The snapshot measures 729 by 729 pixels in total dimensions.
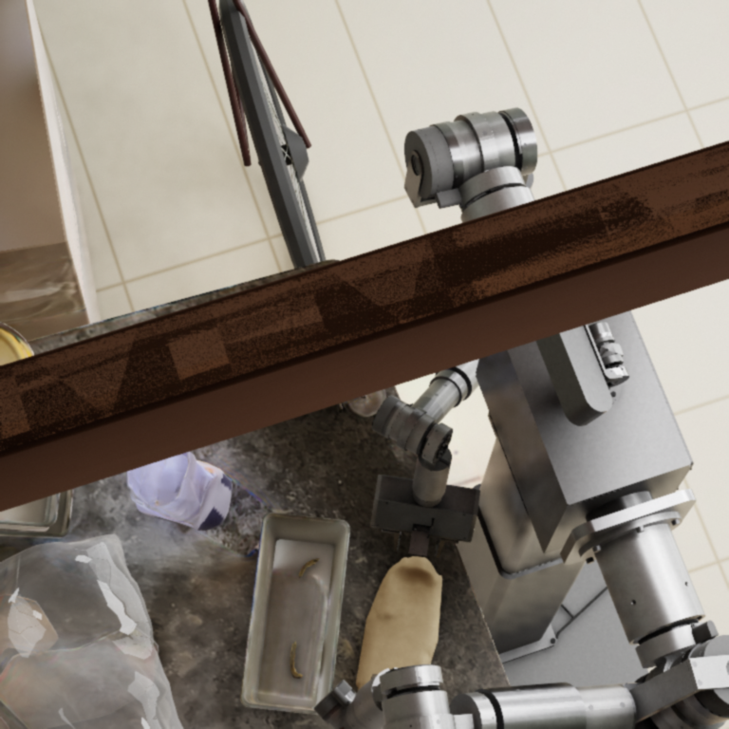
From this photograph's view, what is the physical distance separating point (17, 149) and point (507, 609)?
1106 millimetres

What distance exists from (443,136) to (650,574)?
0.646 meters

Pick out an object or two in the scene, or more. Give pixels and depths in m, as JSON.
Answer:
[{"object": "grey metal loaf pan", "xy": [305, 622], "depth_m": 3.078}]

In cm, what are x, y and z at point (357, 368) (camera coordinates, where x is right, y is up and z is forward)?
(-0.5, -0.3, 136.7)

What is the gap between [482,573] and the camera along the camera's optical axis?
10.827 ft

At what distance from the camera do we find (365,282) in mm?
1332

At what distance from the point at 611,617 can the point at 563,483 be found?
139.1 centimetres

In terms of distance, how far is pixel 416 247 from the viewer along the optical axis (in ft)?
4.481

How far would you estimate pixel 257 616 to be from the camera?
9.944ft

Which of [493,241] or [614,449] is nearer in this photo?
[493,241]

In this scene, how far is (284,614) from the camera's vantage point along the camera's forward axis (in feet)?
10.108

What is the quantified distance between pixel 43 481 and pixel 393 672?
1082 millimetres

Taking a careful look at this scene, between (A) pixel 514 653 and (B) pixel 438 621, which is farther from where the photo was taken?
(A) pixel 514 653

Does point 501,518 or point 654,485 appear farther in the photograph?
point 501,518

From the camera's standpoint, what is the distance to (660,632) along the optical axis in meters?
2.529

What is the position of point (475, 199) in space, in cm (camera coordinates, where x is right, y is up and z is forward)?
(15.1, 22.5, 277.8)

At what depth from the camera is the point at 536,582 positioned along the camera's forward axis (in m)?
3.242

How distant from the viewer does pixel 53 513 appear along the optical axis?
299.6 centimetres
